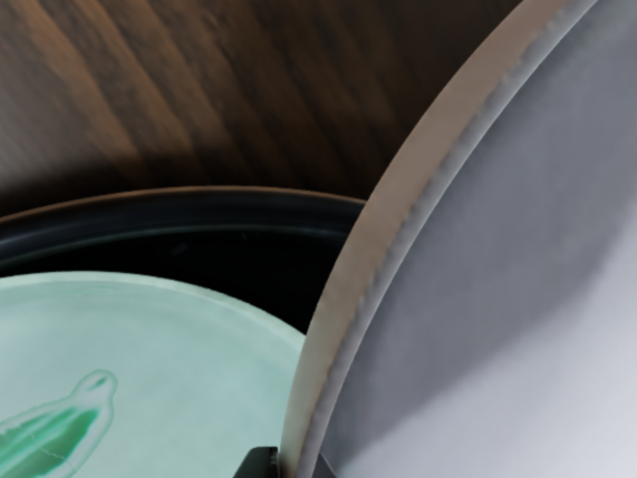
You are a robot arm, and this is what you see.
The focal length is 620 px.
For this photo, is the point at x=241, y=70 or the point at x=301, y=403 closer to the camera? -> point at x=301, y=403
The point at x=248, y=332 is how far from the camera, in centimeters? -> 17.5
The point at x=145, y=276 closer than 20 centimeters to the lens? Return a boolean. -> True
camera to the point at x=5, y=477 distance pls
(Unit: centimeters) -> 16.6
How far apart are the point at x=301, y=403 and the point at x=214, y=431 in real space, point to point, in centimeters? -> 11.8
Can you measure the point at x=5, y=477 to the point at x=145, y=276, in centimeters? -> 7.9
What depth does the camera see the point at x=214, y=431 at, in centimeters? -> 18.1
